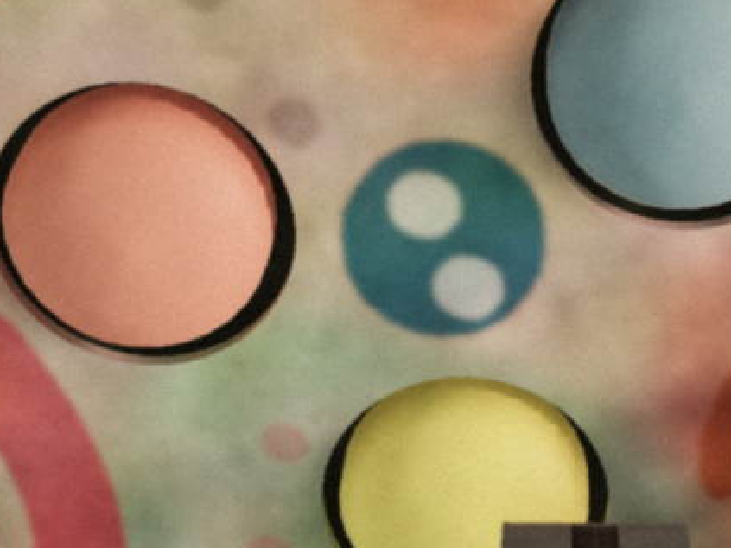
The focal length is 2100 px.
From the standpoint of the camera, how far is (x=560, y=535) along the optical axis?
0.486 feet

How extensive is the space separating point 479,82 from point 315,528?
0.138 ft

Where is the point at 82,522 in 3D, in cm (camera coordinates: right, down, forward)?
(-2.4, 2.1, 17.7)

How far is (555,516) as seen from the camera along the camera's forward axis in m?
0.170

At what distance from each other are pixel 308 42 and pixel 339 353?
26mm

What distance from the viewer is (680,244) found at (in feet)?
0.533

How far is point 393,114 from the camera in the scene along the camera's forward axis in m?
0.160

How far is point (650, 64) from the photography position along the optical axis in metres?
0.152

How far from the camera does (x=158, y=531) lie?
0.581 ft

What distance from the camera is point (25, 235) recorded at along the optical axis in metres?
0.163

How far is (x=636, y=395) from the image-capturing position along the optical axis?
0.168 metres

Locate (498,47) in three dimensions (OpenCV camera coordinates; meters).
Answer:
(0.010, -0.017, 0.157)

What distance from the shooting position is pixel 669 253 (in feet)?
0.534

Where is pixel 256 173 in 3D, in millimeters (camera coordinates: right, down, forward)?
(-8, -8, 164)
